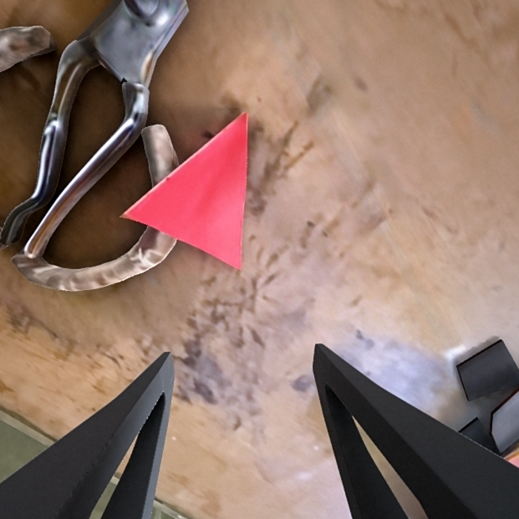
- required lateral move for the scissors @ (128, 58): left
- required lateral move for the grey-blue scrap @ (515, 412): right
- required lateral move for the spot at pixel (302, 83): right
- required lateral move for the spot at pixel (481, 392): right
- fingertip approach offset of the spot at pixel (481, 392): 44 millimeters
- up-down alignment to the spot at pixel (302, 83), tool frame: up by 110 millimeters
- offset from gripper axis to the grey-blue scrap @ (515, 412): right by 191 millimeters and down by 88 millimeters
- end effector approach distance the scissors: 53 millimeters
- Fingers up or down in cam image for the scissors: up
